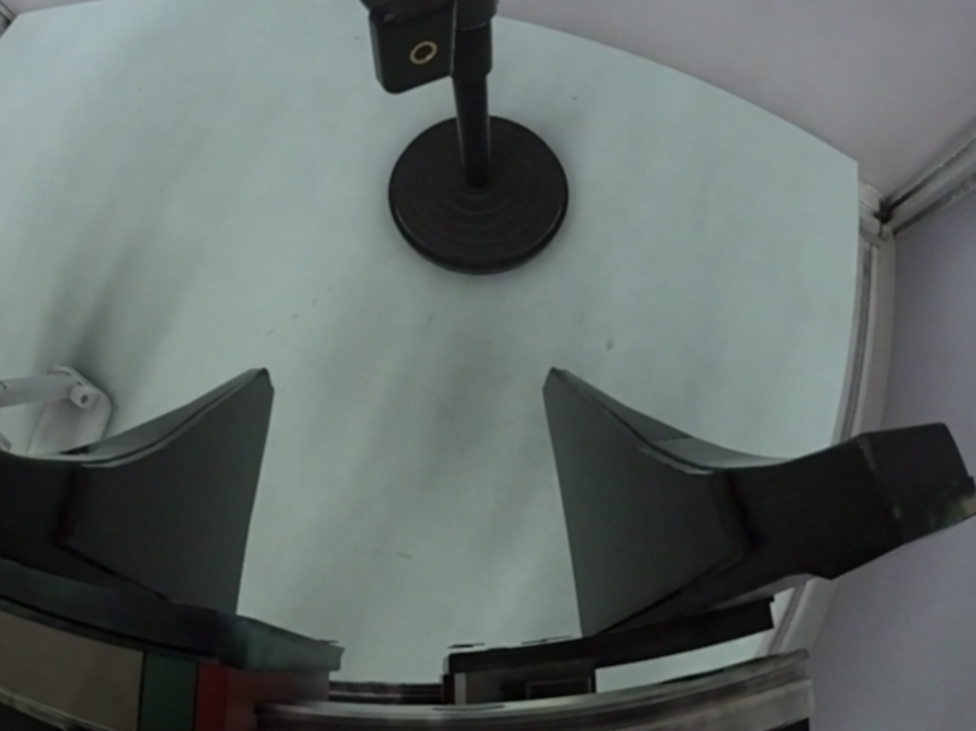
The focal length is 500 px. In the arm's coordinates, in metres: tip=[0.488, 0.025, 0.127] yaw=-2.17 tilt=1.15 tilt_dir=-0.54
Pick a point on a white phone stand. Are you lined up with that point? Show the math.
White phone stand: pixel (83, 407)
Going straight down, the gripper lands at: (442, 412)
Error right in the image ~ -0.257 m
Error up in the image ~ 0.000 m
Image right, in the arm's axes = (cos(yaw), sin(yaw)) = (cos(-2.17), sin(-2.17)) = (-0.564, -0.826)
Image up, in the arm's axes = (-sin(yaw), cos(yaw)) = (0.826, -0.564)
Move = error right * image right + error up * image up = -0.257 * (-0.564, -0.826) + 0.000 * (0.826, -0.564) = (0.145, 0.212) m
Goal = tip + move = (0.488, 0.025) + (0.145, 0.212) = (0.633, 0.237) m
Distance to move = sqrt(0.145**2 + 0.212**2) = 0.257 m
Lined up (within 0.02 m)? 0.257 >= 0.02, so no
